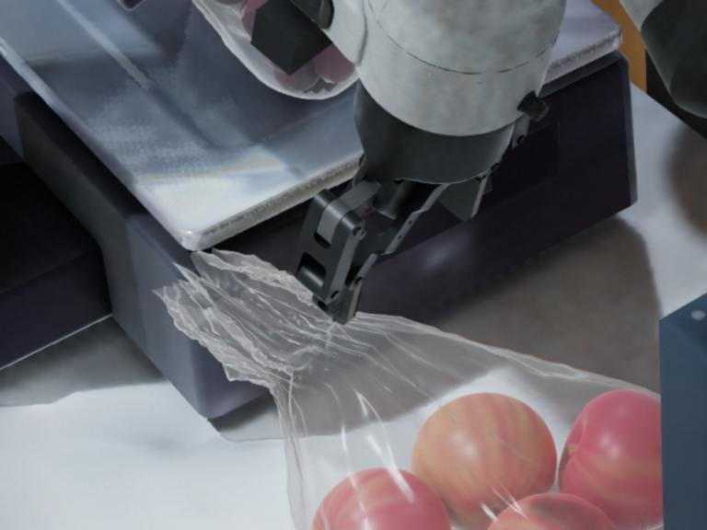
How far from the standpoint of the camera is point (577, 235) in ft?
5.686

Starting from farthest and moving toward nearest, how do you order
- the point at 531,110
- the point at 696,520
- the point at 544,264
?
the point at 544,264 > the point at 531,110 > the point at 696,520

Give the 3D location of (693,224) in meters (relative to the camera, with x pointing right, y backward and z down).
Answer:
(0.208, -1.731, -0.025)

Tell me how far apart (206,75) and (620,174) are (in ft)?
0.846

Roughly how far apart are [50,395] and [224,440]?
11.5 cm

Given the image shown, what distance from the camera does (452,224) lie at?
1639 millimetres

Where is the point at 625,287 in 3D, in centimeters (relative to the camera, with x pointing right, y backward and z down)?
(16.3, -169.5, 1.4)

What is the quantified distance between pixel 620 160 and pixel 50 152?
13.32 inches

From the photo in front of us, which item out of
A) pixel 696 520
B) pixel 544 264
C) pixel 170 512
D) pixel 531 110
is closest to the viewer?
pixel 696 520

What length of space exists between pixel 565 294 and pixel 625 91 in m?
0.128

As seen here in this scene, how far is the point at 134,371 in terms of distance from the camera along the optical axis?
167.9 centimetres

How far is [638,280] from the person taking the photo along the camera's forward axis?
5.573 feet

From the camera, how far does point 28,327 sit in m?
1.650

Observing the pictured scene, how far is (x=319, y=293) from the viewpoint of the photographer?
1329 millimetres

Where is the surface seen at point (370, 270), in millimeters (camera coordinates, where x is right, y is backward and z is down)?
(10, -1622, 3)

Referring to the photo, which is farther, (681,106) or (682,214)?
(682,214)

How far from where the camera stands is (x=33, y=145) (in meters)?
1.681

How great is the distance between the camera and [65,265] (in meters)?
1.642

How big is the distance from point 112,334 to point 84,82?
0.161 metres

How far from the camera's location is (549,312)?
168.5 centimetres

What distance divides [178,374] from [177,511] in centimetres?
8.1

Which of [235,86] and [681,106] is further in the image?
[235,86]

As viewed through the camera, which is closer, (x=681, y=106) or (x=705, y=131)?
(x=681, y=106)
